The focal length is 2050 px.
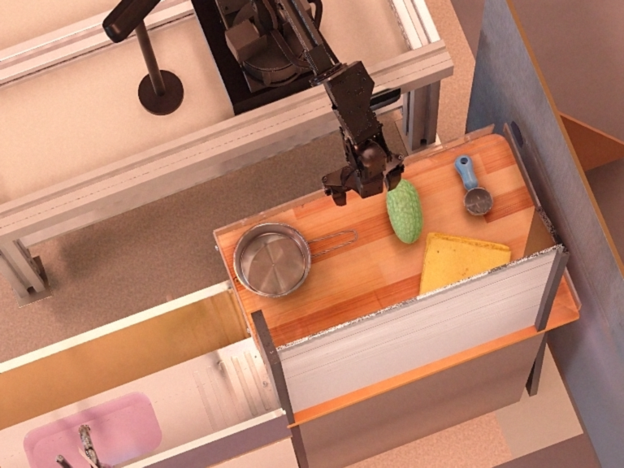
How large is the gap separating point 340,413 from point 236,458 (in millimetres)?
147

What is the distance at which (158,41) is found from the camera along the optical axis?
8.933 feet

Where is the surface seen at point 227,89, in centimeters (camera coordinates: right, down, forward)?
(-10.9, -18.6, 265.4)

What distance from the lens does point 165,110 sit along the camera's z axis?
2.685 meters

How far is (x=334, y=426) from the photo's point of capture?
8.752ft

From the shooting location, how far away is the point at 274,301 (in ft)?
8.451

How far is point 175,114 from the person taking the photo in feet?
8.845

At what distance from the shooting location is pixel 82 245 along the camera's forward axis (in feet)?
10.290

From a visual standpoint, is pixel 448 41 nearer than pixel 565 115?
No

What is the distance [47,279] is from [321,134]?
46.2 cm

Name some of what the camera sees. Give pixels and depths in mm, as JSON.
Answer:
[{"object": "long white strip", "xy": [129, 319], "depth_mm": 2655}, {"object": "silver metal pot", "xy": [270, 245], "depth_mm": 2593}, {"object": "green bitter gourd", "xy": [402, 197], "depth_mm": 2561}]

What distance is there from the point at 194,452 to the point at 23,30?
0.641 m

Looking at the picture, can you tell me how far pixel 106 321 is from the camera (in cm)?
310.5

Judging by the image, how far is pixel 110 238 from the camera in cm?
313.8

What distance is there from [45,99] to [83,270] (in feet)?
1.573

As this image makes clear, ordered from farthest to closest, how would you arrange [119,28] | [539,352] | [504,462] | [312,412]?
[504,462] → [539,352] → [312,412] → [119,28]

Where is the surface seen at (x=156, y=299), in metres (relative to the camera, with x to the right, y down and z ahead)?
(-0.236, 0.099, 3.111)

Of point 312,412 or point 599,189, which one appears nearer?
point 312,412
